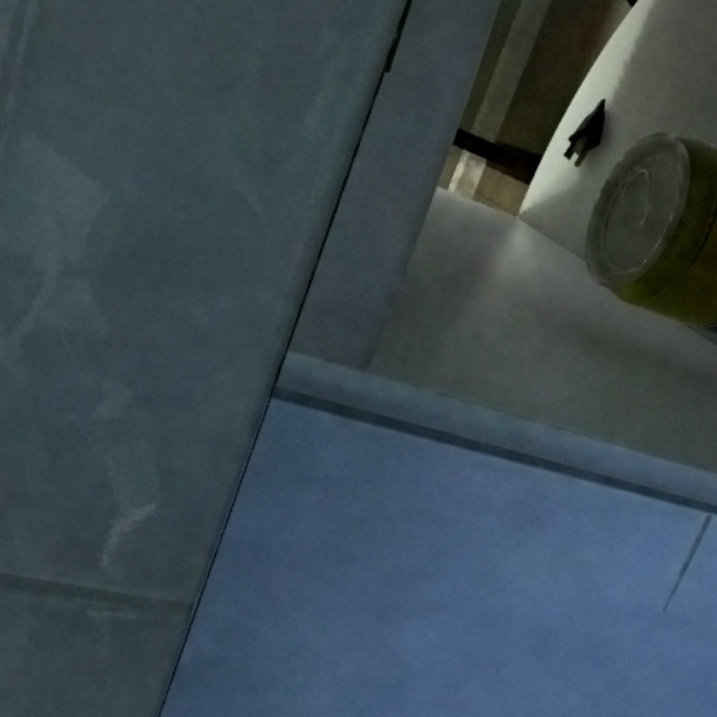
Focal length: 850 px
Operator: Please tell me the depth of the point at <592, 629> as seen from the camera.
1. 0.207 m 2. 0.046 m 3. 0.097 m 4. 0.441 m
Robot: 1.
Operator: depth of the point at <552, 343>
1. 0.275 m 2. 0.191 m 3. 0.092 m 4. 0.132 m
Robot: 1.
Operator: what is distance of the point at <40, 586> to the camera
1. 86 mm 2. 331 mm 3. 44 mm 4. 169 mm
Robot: 4.
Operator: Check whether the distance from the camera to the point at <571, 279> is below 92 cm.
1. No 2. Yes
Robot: 2.
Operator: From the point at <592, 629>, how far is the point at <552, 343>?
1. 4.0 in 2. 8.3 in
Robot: 1.
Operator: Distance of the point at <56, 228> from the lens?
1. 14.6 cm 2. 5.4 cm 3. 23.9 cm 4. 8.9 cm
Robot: 1.
